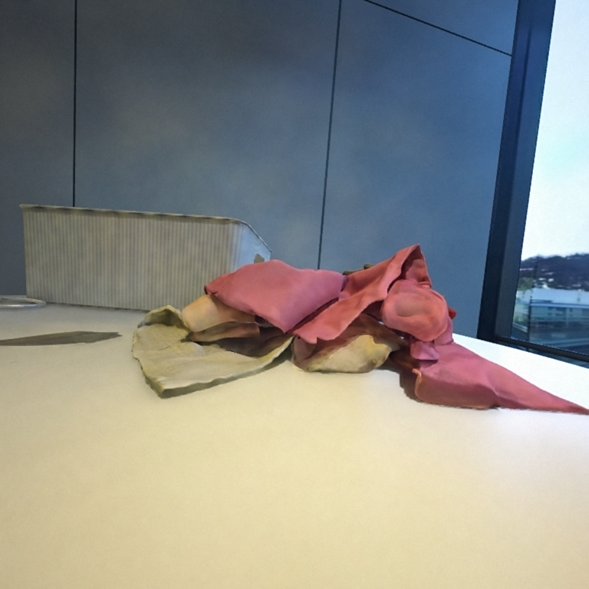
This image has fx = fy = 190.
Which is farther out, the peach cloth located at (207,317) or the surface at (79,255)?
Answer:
the surface at (79,255)
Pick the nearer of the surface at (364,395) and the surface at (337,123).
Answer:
the surface at (364,395)
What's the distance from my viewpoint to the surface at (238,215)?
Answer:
~829 millimetres
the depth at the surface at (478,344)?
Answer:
~263 millimetres
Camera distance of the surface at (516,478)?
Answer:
~67 millimetres
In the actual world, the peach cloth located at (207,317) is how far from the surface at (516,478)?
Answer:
~180 millimetres
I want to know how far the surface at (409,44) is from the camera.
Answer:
~913 millimetres
